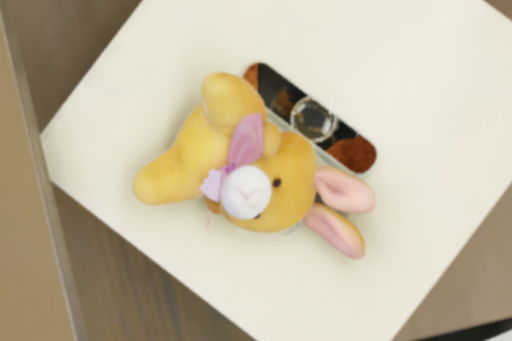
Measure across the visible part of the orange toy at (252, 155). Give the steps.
True size ≈ 7.2 cm
Endpoints: (176, 135), (371, 187)
Size in pixels = √((371 − 176)² + (187 − 135)²) = 202 px
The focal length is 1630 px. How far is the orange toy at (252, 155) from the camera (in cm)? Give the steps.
Distance = focal length × true size ÷ size in pixels = 1630 × 7.2 ÷ 202 = 58.1 cm
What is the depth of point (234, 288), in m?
0.602
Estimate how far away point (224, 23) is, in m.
0.608
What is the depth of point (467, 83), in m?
0.599
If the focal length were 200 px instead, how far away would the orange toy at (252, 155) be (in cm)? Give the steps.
Distance = focal length × true size ÷ size in pixels = 200 × 7.2 ÷ 202 = 7.1 cm
